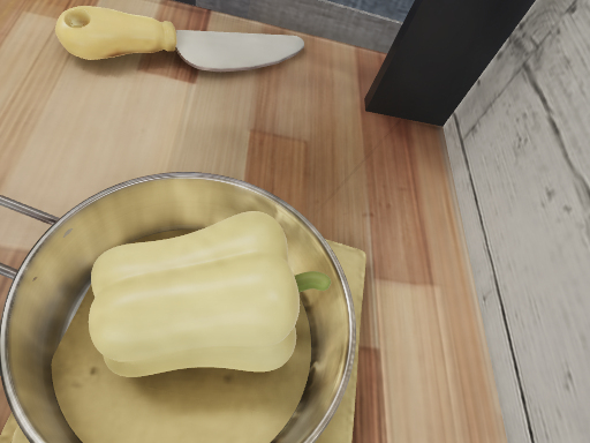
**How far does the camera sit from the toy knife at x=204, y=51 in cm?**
23 cm

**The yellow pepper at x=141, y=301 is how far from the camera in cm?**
12 cm

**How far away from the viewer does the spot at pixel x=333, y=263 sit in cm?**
15 cm

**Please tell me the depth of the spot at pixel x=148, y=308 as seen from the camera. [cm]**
12 cm

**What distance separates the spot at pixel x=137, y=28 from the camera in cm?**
22 cm

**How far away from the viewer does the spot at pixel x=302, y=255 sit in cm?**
16 cm

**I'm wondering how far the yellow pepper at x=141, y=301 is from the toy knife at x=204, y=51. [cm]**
16 cm

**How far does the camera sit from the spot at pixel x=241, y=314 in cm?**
12 cm

